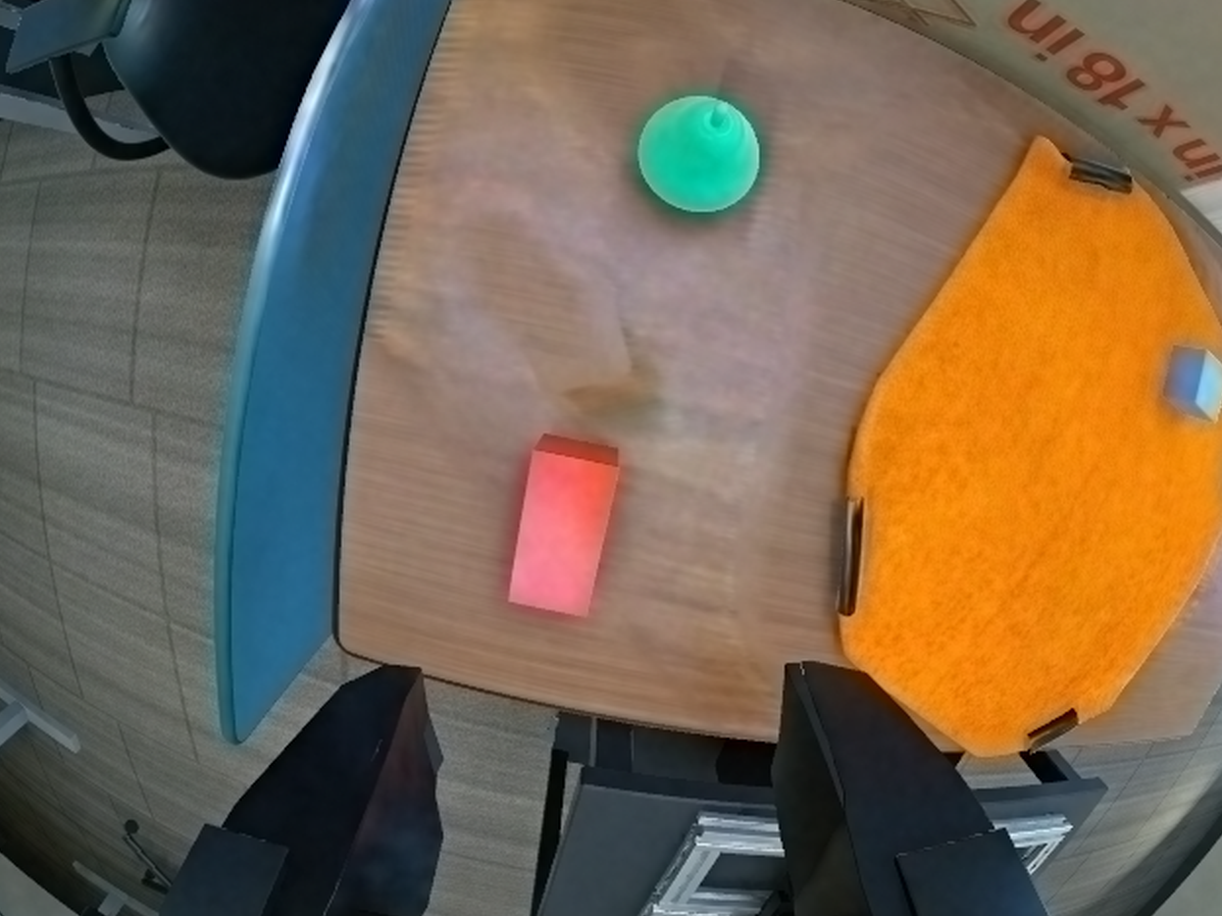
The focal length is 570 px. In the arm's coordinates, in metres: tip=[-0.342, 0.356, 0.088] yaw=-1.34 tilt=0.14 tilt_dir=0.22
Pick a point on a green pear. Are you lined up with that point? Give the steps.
Green pear: at (705, 134)
Where the gripper would land: (611, 492)
Offset right in the picture ≈ 0.027 m
Offset up in the picture ≈ 0.112 m
Picture right, in the arm's axes = (cos(yaw), sin(yaw)) = (cos(-1.34), sin(-1.34)) = (0.229, -0.973)
Picture up, in the arm's axes = (-sin(yaw), cos(yaw)) = (0.973, 0.229)
Move = offset right × picture right + offset up × picture up = 0.027 × (0.229, -0.973) + 0.112 × (0.973, 0.229) = (0.115, -0.001) m
Target = tip + move = (-0.342, 0.356) + (0.115, -0.001) = (-0.227, 0.355) m
Length of the move = √(0.115² + (-0.001)²) = 0.115 m
Lined up (within 0.02 m)? 0.115 ≥ 0.02, so no
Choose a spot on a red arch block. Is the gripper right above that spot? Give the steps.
Red arch block: at (571, 505)
Where the gripper would land: (611, 492)
Offset right in the picture ≈ -0.013 m
Offset up in the picture ≈ -0.004 m
Picture right, in the arm's axes = (cos(yaw), sin(yaw)) = (cos(-1.34), sin(-1.34)) = (0.229, -0.973)
Picture up, in the arm's axes = (-sin(yaw), cos(yaw)) = (0.973, 0.229)
Move = offset right × picture right + offset up × picture up = -0.013 × (0.229, -0.973) + (-0.004) × (0.973, 0.229) = (-0.007, 0.012) m
Target = tip + move = (-0.342, 0.356) + (-0.007, 0.012) = (-0.349, 0.368) m
Length of the move = √((-0.007)² + 0.012²) = 0.014 m
Lined up (within 0.02 m)? 0.014 < 0.02, so yes
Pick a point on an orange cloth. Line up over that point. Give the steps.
Orange cloth: at (1109, 524)
Where the gripper would land: (611, 492)
Offset right in the picture ≈ 0.264 m
Offset up in the picture ≈ -0.029 m
Picture right, in the arm's axes = (cos(yaw), sin(yaw)) = (cos(-1.34), sin(-1.34)) = (0.229, -0.973)
Picture up, in the arm's axes = (-sin(yaw), cos(yaw)) = (0.973, 0.229)
Move = offset right × picture right + offset up × picture up = 0.264 × (0.229, -0.973) + (-0.029) × (0.973, 0.229) = (0.032, -0.264) m
Target = tip + move = (-0.342, 0.356) + (0.032, -0.264) = (-0.310, 0.092) m
Length of the move = √(0.032² + (-0.264)²) = 0.266 m
Already lined up (within 0.02 m)? 0.266 ≥ 0.02, so no
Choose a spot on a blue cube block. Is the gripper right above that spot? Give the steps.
Blue cube block: at (1197, 385)
Where the gripper would land: (611, 492)
Offset right in the picture ≈ 0.296 m
Offset up in the picture ≈ 0.053 m
Picture right, in the arm's axes = (cos(yaw), sin(yaw)) = (cos(-1.34), sin(-1.34)) = (0.229, -0.973)
Picture up, in the arm's axes = (-sin(yaw), cos(yaw)) = (0.973, 0.229)
Move = offset right × picture right + offset up × picture up = 0.296 × (0.229, -0.973) + 0.053 × (0.973, 0.229) = (0.119, -0.276) m
Target = tip + move = (-0.342, 0.356) + (0.119, -0.276) = (-0.223, 0.080) m
Length of the move = √(0.119² + (-0.276)²) = 0.301 m
Lined up (within 0.02 m)? 0.301 ≥ 0.02, so no
